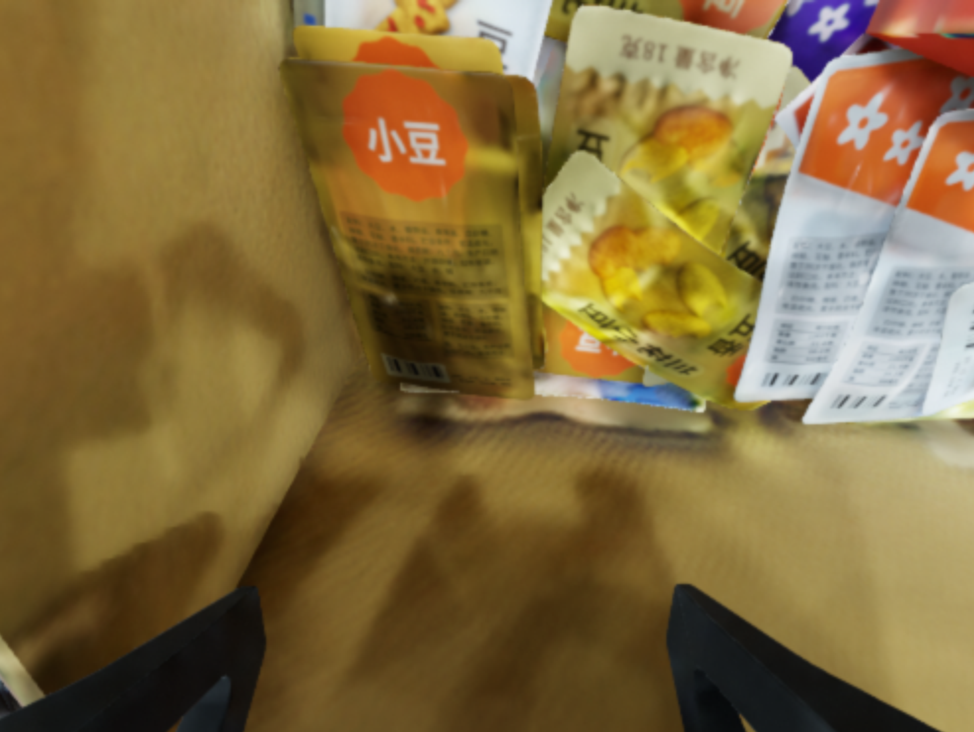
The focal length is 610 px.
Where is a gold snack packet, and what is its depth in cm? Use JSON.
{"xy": [365, 131], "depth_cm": 17.3}
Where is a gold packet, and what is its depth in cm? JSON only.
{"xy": [649, 306], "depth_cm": 21.1}
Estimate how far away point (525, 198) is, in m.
0.185
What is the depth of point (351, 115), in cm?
17.1
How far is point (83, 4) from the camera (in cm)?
9.6
